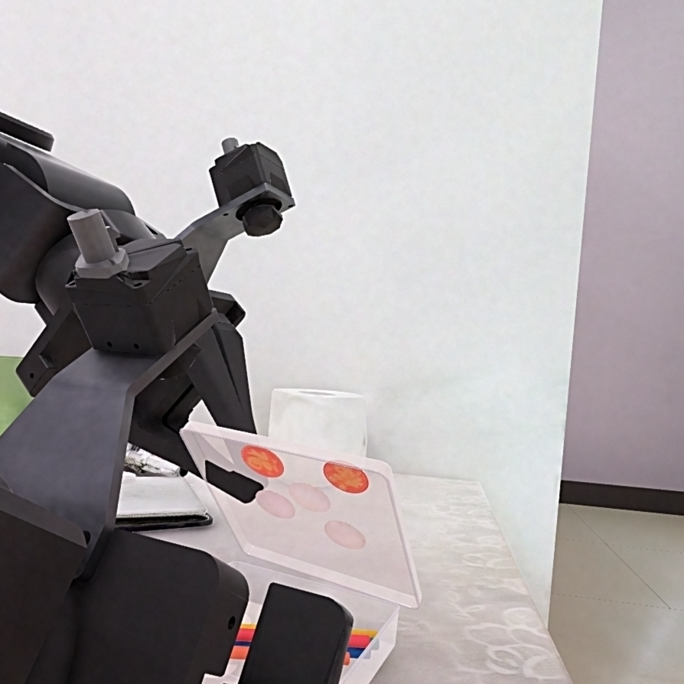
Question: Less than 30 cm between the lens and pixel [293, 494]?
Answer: Yes.

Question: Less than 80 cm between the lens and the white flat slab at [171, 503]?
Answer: Yes.

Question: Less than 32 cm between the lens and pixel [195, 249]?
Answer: Yes.

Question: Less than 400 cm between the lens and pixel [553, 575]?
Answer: Yes.

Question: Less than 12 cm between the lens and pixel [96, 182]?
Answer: No.

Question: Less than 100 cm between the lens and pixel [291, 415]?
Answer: Yes.

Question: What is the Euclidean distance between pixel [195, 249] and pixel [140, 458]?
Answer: Measured in 3D, the distance from pixel [195, 249] to pixel [140, 458] is 43.5 cm.

